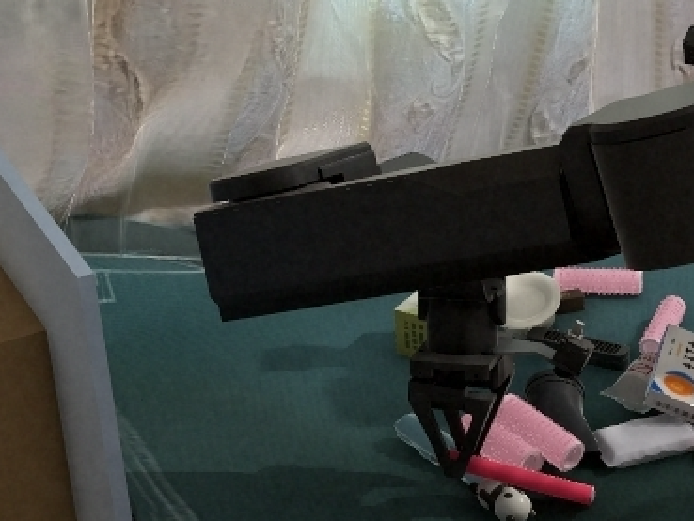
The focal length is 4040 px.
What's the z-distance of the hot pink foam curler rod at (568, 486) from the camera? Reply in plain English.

Roughly 3.23 meters from the viewpoint.

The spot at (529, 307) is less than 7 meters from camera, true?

yes

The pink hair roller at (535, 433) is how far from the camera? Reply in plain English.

Approximately 3.28 meters.

